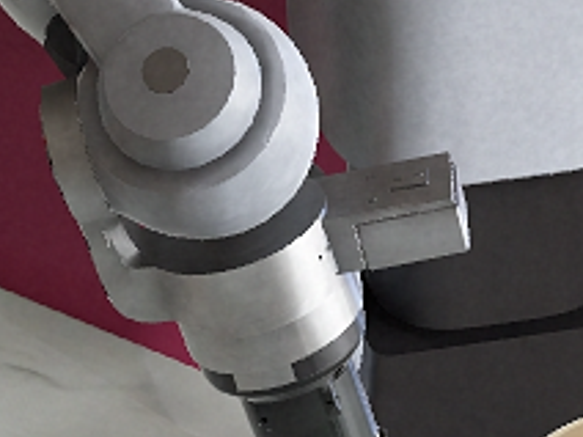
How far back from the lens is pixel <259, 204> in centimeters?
171 cm.
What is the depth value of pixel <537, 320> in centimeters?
239 cm.
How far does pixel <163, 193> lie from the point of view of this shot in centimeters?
170 cm.
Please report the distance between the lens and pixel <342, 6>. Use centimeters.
228 cm.
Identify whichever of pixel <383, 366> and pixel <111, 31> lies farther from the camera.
Pixel <383, 366>.
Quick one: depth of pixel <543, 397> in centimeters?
241 cm.
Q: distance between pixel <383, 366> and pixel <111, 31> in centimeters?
69 cm.
